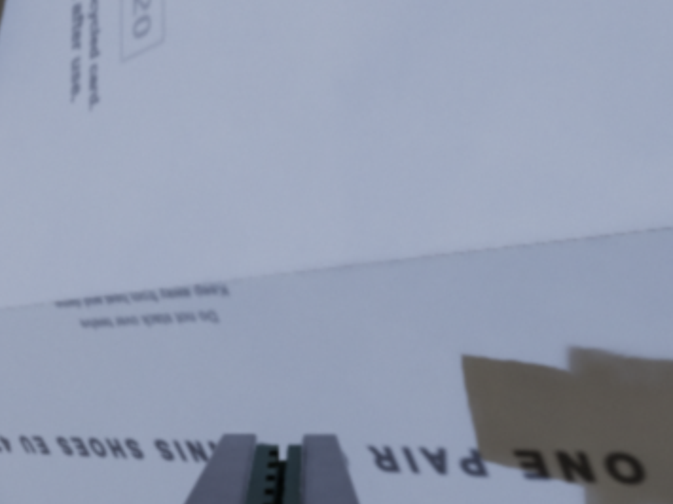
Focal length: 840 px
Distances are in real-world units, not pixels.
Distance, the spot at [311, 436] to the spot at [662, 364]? 2.6 in.
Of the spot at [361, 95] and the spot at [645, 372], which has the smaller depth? The spot at [645, 372].
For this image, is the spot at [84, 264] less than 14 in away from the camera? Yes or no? Yes.
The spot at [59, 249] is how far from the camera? 9.5 in.
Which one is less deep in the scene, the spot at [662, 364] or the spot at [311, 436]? The spot at [311, 436].
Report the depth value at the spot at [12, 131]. 10.4 in.
